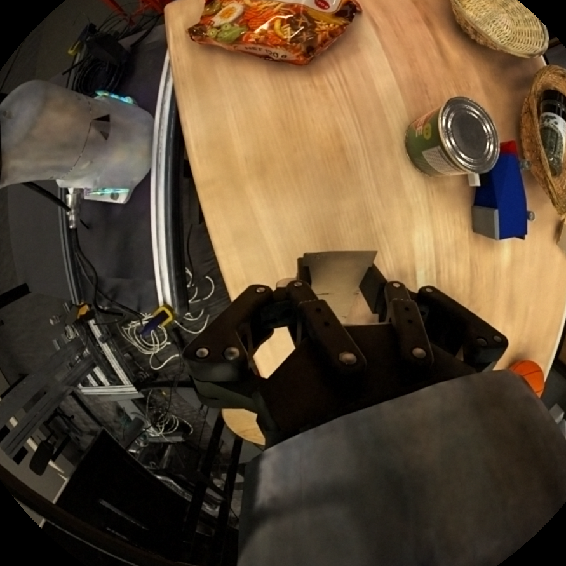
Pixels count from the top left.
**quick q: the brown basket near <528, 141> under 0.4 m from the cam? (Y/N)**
Y

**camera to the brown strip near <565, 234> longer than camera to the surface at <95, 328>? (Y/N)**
N

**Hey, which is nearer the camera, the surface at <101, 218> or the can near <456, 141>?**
The can near <456, 141>

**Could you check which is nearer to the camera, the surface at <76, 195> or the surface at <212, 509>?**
The surface at <76, 195>

